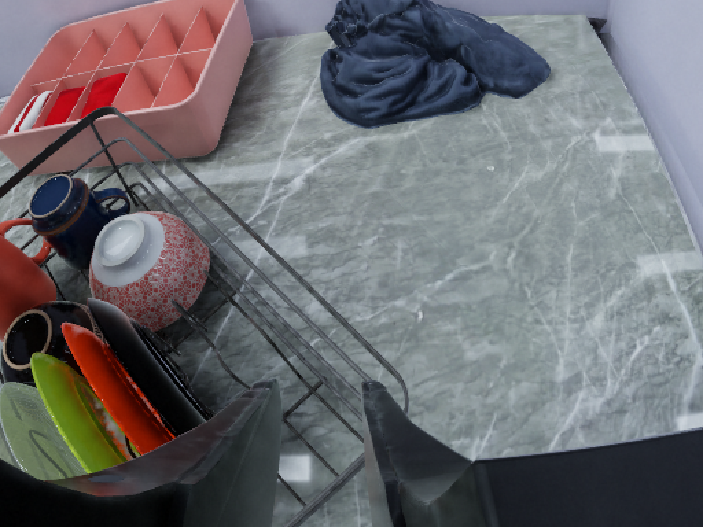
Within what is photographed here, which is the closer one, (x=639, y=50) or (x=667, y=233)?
(x=667, y=233)

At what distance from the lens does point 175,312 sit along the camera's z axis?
41.5cm

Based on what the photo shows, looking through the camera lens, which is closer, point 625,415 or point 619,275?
point 625,415

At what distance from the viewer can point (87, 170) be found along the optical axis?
0.579 meters

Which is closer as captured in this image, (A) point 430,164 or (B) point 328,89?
(A) point 430,164

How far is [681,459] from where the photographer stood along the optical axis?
0.088 ft

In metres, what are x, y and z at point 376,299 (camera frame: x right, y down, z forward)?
(0.021, 0.030, 0.433)

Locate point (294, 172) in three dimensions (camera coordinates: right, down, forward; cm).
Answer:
(-5.7, -9.1, 52.1)

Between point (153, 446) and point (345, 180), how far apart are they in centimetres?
31.6

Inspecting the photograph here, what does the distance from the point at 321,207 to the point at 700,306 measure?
35.4 centimetres

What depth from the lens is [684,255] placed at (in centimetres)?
40.7

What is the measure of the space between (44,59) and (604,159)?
722 mm

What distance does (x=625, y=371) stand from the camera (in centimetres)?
36.6

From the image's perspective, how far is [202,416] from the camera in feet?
0.996

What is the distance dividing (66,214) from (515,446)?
411 mm

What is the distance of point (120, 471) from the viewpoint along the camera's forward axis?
7.0 cm

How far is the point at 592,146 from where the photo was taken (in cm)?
48.5
